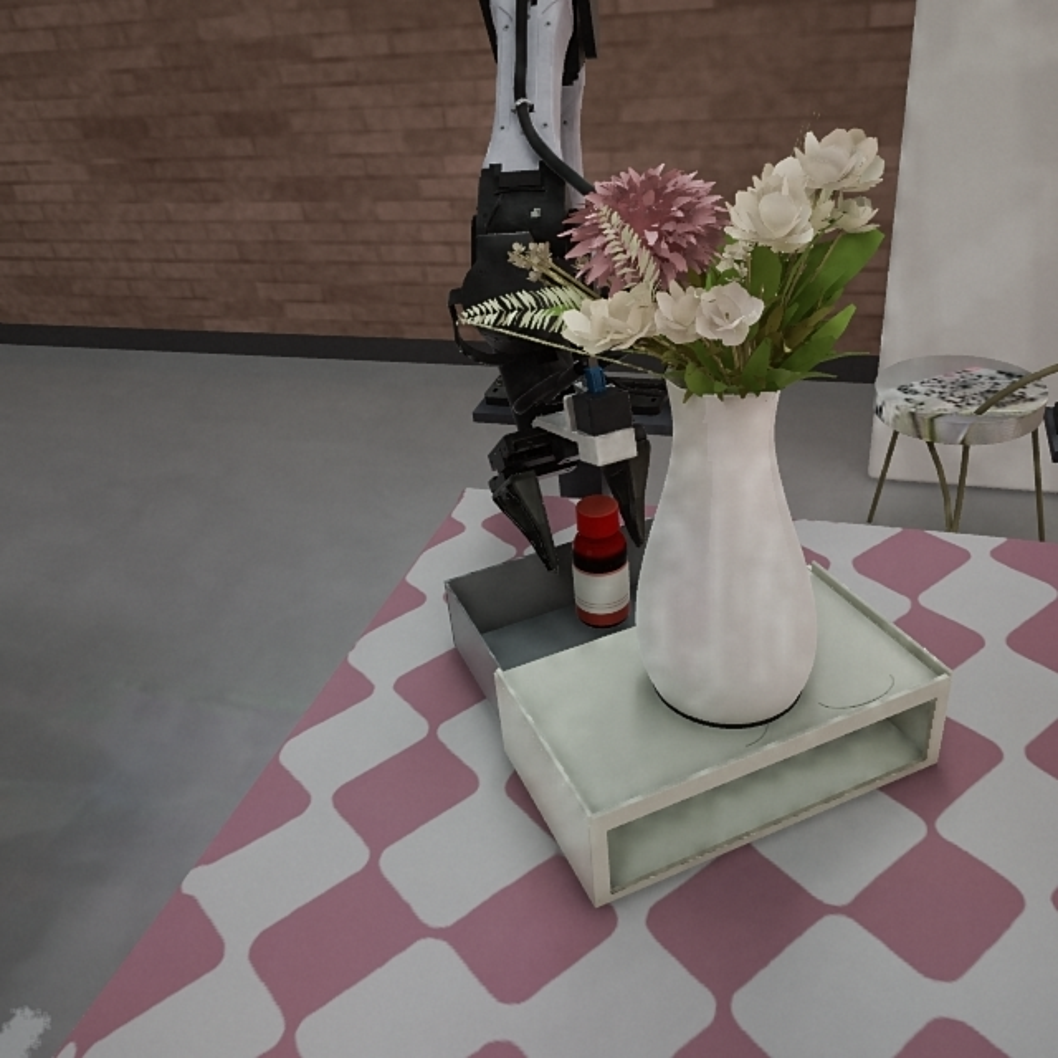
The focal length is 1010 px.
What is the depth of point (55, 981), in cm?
145.7
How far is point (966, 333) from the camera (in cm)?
216.5
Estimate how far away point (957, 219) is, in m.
2.050
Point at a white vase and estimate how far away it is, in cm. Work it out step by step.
Position in the image: (734, 566)
Edges: (644, 552), (803, 552)
Size in pixels = 803 - 644 = 159 px
True size ≈ 8.8 cm
Depth = focal length × true size / size in pixels = 1010 × 8.8 / 159 = 55.9 cm
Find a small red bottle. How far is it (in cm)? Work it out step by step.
Position in the image: (595, 562)
Edges: (573, 581), (629, 578)
Size in pixels = √((629 - 573)² + (581 - 578)²) = 56 px
True size ≈ 4.2 cm
Depth = focal length × true size / size in pixels = 1010 × 4.2 / 56 = 75.8 cm
